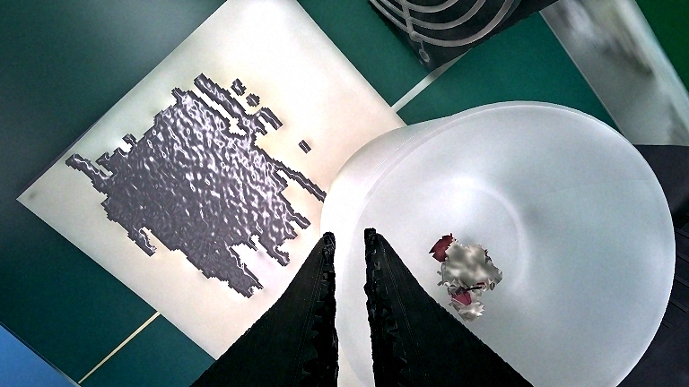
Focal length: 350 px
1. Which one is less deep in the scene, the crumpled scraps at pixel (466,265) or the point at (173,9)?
the crumpled scraps at pixel (466,265)
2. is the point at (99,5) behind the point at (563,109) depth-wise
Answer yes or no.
yes
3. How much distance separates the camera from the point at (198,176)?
approx. 16.7 centimetres
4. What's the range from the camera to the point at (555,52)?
approx. 18.3 centimetres
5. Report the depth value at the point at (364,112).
approx. 17.4 centimetres
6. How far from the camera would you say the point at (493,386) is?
approx. 4.1 centimetres
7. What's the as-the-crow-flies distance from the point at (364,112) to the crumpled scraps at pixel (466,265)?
approx. 9.7 centimetres
